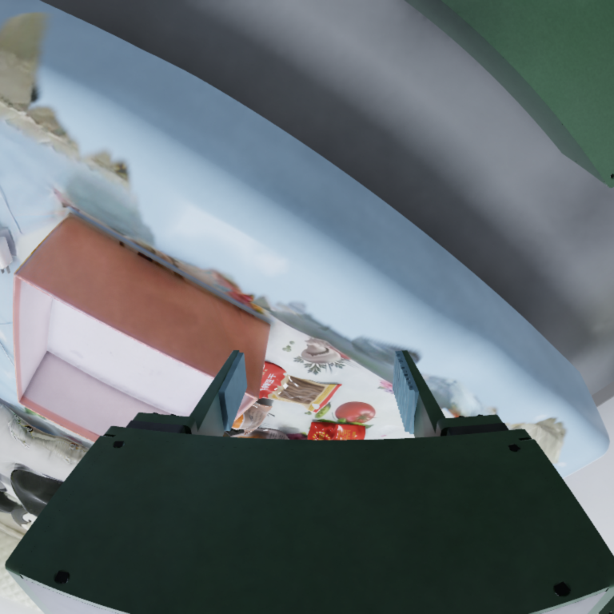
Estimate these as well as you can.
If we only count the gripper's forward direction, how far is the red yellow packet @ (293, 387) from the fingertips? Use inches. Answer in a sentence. The approach-axis offset between the TCP and the red yellow packet @ (293, 387) is 11.5 inches.
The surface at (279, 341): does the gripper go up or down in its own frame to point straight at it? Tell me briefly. You'd move down.
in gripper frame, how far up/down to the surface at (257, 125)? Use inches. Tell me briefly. The gripper should go 7.9 inches up.
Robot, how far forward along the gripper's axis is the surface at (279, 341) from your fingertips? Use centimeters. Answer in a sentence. Along the tool axis, the surface at (279, 341) sits beyond the tool tip by 26.2 centimeters.
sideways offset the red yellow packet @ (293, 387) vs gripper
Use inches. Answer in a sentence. The TCP must translate sideways to align with the red yellow packet @ (293, 387), by 1.8 inches left.
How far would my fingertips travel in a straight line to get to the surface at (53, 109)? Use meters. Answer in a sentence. The gap between the jaw tips and the surface at (53, 109) is about 0.394 meters.
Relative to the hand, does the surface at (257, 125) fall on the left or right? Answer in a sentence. To line up with the surface at (257, 125), the gripper must shift left.
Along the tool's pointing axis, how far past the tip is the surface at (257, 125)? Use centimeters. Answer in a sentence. Counting only the direction the gripper points, the surface at (257, 125) is ahead of the jaw tips by 38.3 centimeters.
